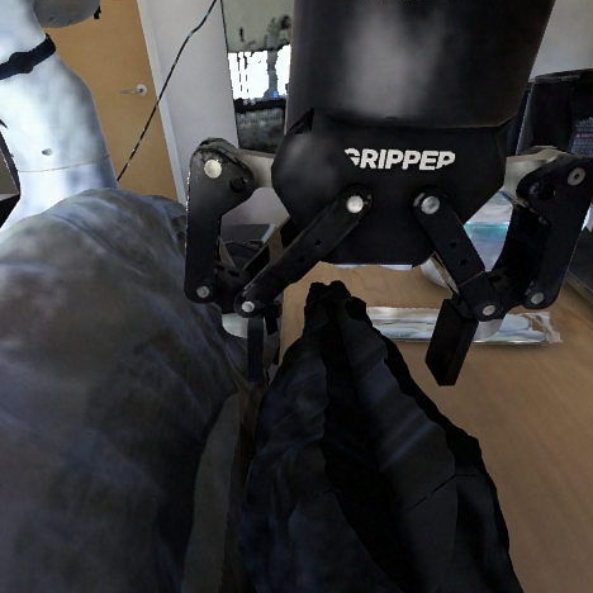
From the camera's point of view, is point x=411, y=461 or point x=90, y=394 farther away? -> point x=90, y=394
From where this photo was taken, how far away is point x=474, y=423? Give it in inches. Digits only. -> 11
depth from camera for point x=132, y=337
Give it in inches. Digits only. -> 9
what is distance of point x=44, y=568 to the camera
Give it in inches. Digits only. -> 5
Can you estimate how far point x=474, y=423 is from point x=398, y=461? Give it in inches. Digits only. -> 7
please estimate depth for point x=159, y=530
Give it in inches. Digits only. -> 7
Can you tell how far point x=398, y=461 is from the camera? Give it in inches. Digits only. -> 6
